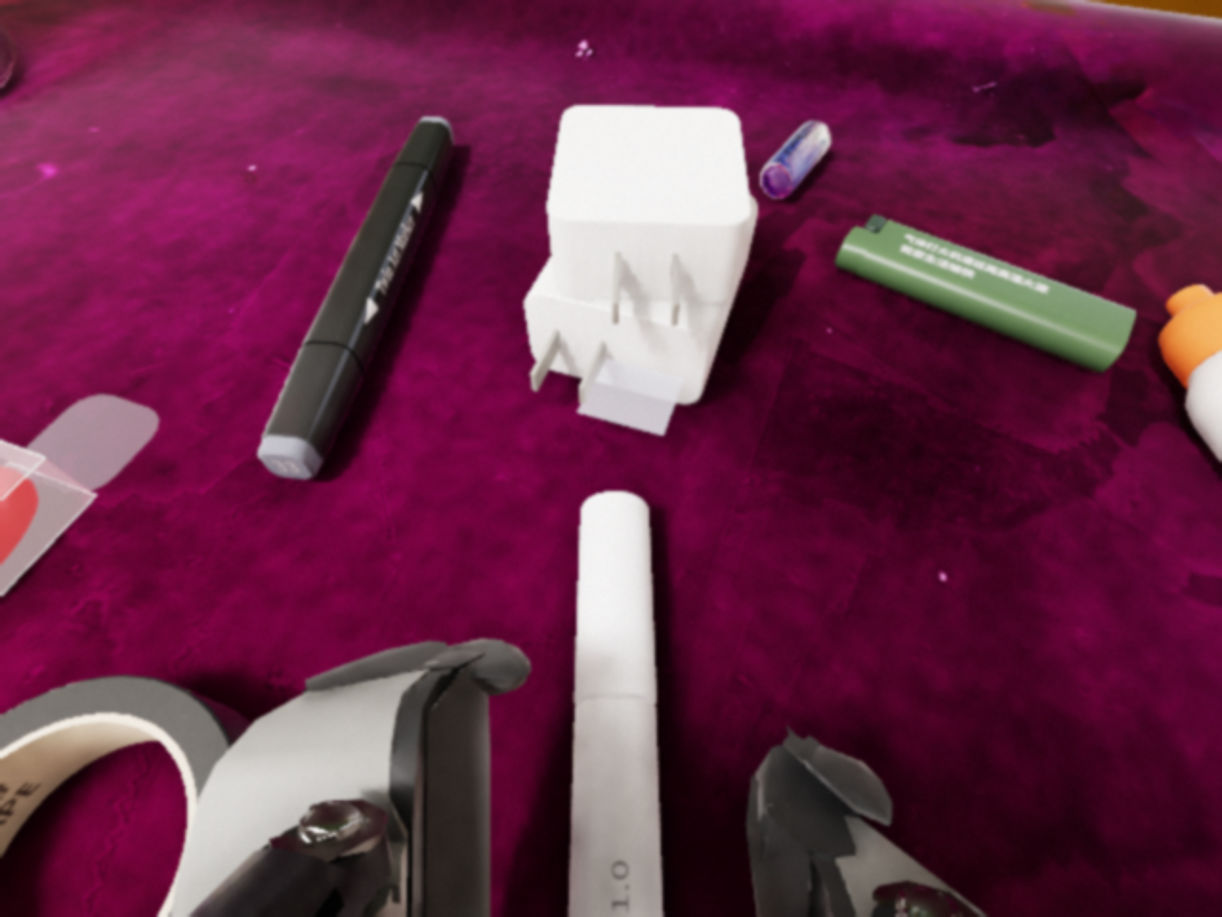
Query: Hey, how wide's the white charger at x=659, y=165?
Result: approx. 4.3 centimeters
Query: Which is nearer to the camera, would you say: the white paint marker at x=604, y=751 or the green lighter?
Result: the white paint marker
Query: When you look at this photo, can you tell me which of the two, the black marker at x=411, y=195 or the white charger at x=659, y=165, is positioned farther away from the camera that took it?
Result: the black marker
